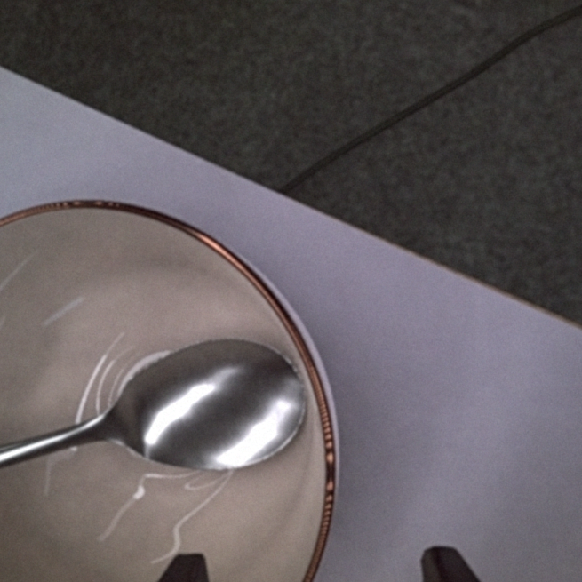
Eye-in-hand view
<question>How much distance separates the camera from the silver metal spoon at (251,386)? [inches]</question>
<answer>6.1</answer>
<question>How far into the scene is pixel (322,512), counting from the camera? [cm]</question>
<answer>11.2</answer>
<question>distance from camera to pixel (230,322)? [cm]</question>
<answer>16.7</answer>
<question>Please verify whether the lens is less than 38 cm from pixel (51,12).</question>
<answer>no</answer>
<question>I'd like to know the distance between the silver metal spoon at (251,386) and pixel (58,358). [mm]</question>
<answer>66</answer>
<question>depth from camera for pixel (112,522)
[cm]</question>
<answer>17.2</answer>
